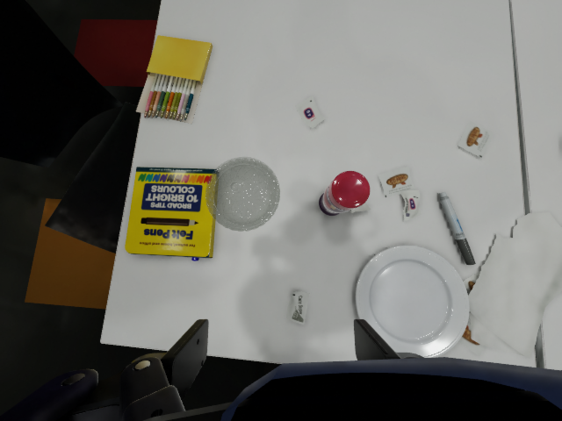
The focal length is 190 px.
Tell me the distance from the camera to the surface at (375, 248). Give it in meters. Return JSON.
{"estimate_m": 0.356}

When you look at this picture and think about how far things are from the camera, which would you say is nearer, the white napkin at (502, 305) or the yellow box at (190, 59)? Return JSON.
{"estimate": "white napkin"}

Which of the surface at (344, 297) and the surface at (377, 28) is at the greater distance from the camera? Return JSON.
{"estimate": "surface at (377, 28)"}

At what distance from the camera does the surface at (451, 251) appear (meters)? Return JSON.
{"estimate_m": 0.350}

